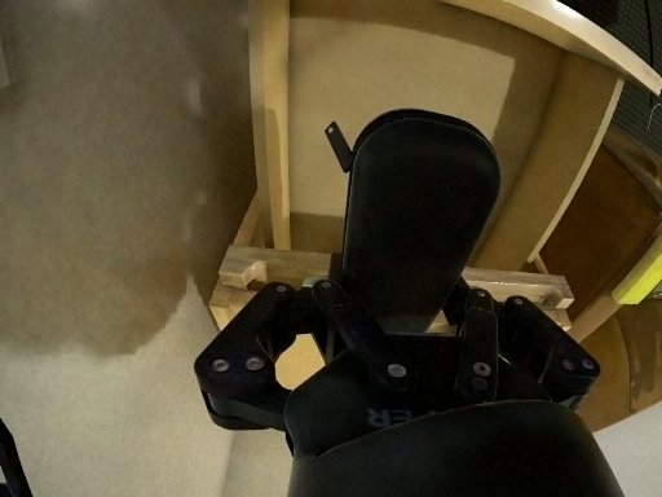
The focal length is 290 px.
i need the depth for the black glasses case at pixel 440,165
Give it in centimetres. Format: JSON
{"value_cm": 9.0}
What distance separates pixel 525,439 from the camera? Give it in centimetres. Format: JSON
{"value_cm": 3.0}
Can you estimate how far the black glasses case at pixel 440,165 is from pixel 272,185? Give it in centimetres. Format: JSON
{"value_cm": 21.0}
